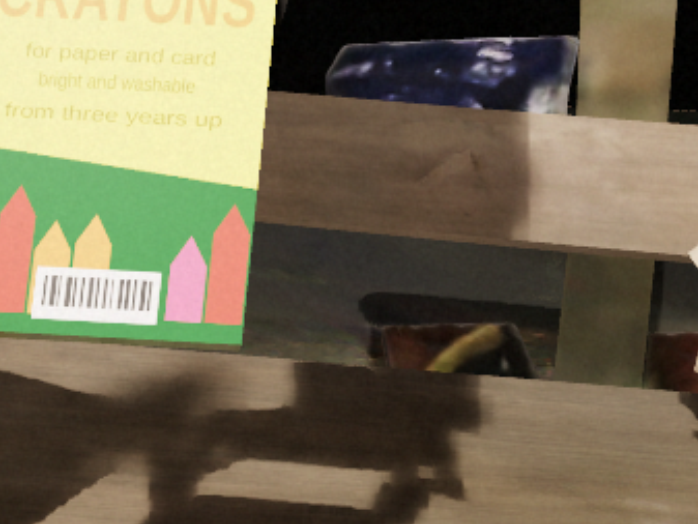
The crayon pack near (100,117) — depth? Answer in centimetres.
Depth: 29.2 cm.
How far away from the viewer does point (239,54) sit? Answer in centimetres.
About 29.8 cm from the camera.
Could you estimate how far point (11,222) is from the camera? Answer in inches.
I'd estimate 11.2 in.
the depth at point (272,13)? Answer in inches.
11.8 in from the camera.
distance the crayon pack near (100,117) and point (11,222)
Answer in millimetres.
That's roughly 31 mm.
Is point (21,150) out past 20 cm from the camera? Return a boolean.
true
